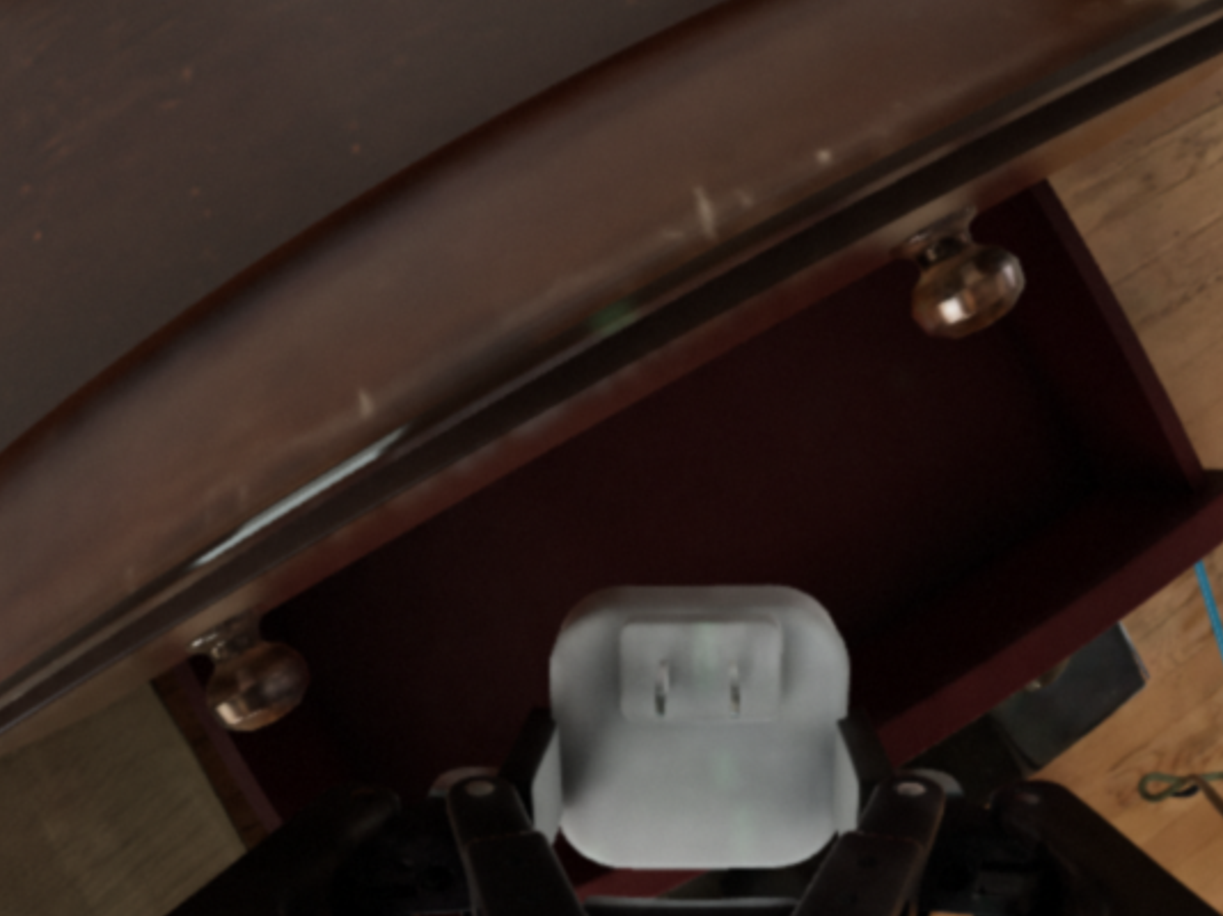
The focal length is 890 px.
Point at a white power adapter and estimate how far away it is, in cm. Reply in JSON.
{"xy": [667, 756], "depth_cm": 16.9}
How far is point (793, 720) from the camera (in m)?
0.17
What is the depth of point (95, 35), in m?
0.11
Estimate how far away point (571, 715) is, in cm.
16.8
